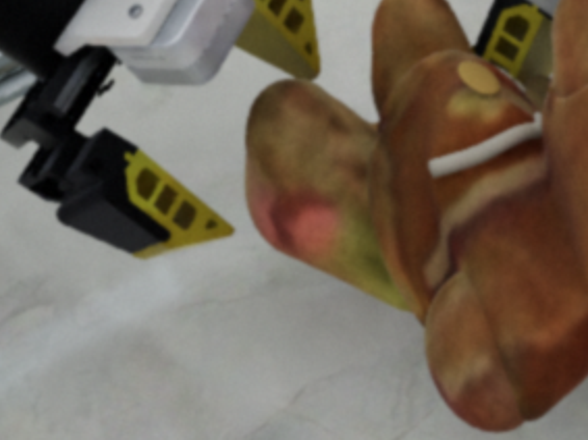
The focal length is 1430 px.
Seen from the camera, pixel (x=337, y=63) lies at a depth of 0.799m.
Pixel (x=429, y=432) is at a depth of 0.699m.
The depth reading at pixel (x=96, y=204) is 0.566m.
